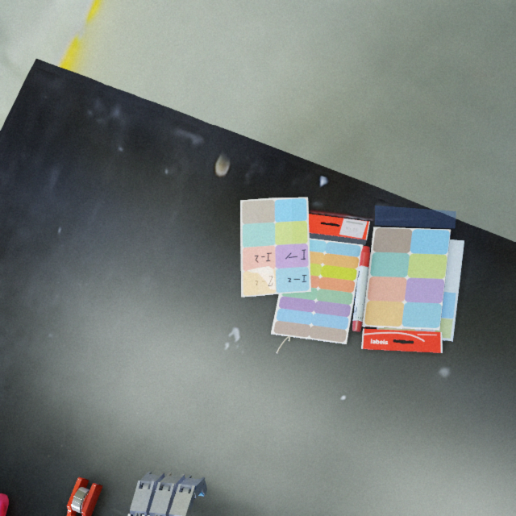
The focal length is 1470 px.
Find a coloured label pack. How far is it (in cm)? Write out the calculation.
Position in the image: (401, 289)
Edge pixels: (401, 328), (412, 228)
Size in the image = √((412 − 401)² + (328 − 228)²) = 101 px
Real size ≈ 17.4 cm
Distance from the camera = focal length × real size / size in the image = 1470 × 17.4 / 101 = 253.2 cm
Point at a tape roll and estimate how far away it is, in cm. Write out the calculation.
Position in the image: (78, 500)
Edge pixels: (75, 511), (84, 487)
Size in the image = √((84 − 75)² + (511 − 487)²) = 26 px
Real size ≈ 4.2 cm
Distance from the camera = focal length × real size / size in the image = 1470 × 4.2 / 26 = 237.5 cm
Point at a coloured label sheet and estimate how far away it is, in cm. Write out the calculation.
Position in the image: (276, 268)
Edge pixels: (273, 198), (276, 294)
Size in the image = √((276 − 273)² + (294 − 198)²) = 96 px
Real size ≈ 17.4 cm
Distance from the camera = focal length × real size / size in the image = 1470 × 17.4 / 96 = 266.4 cm
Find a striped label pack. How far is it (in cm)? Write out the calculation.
Position in the image: (323, 310)
Edge pixels: (308, 339), (332, 216)
Size in the image = √((332 − 308)² + (339 − 216)²) = 125 px
Real size ≈ 21.9 cm
Distance from the camera = focal length × real size / size in the image = 1470 × 21.9 / 125 = 257.5 cm
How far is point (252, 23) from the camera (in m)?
3.526
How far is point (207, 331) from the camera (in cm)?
256.3
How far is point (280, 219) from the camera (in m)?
2.576
